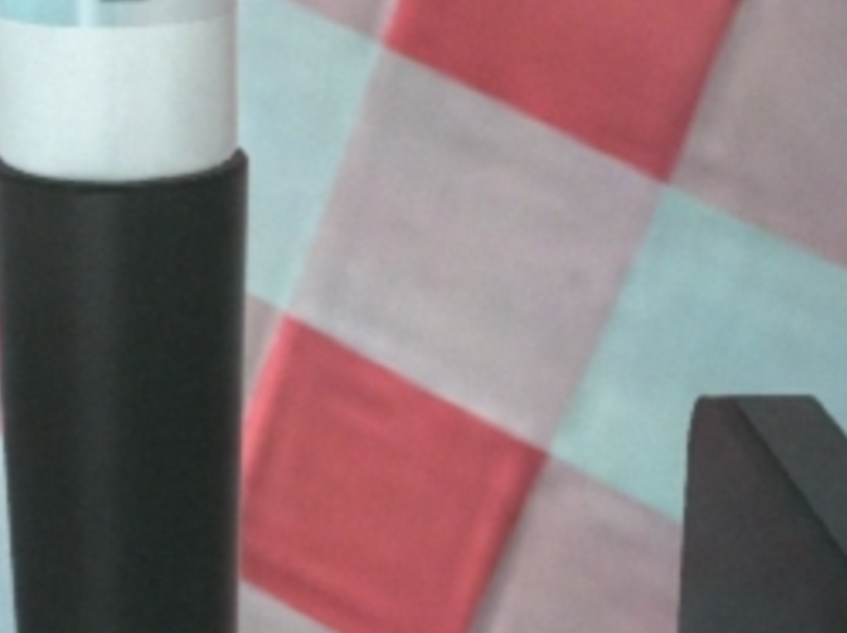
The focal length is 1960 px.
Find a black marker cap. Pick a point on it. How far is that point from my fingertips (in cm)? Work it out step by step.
Where the fingertips would meet: pixel (235, 551), depth ~ 12.4 cm
Black marker cap: pixel (100, 546), depth ~ 11.9 cm
Ahead = object depth - fingertip depth = 11.9 - 12.4 = -0.5 cm
Right of the fingertips ~ -0.8 cm
Down from the fingertips ~ -0.1 cm
Straight-line distance = sqrt(ahead**2 + right**2 + down**2) = sqrt((-0.5)**2 + (-0.8)**2 + (-0.1)**2) = 0.9 cm
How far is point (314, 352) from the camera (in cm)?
27.0
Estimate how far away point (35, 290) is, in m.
0.116
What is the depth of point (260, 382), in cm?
27.5
